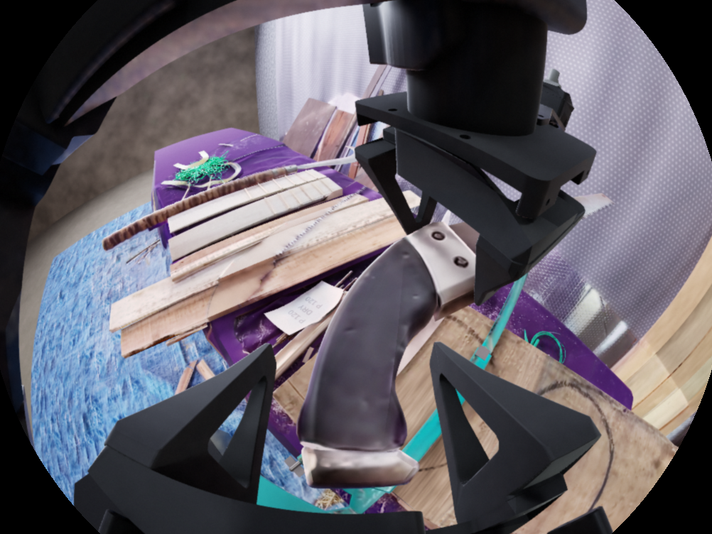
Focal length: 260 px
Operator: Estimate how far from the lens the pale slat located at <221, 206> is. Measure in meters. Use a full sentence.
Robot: From the lens, the pale slat located at <221, 206> is about 0.489 meters away.
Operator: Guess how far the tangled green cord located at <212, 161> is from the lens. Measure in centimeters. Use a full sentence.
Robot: The tangled green cord located at <212, 161> sits 64.9 centimeters from the camera.
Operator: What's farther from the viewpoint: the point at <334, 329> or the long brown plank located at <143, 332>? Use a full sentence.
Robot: Out of the point at <334, 329> and the long brown plank located at <143, 332>, the one further from the camera is the long brown plank located at <143, 332>.
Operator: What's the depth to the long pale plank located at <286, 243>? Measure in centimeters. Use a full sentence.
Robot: The distance from the camera to the long pale plank located at <286, 243> is 42.4 centimeters.
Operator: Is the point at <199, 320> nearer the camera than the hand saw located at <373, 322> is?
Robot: no
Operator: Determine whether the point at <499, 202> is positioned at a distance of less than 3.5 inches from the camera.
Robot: yes
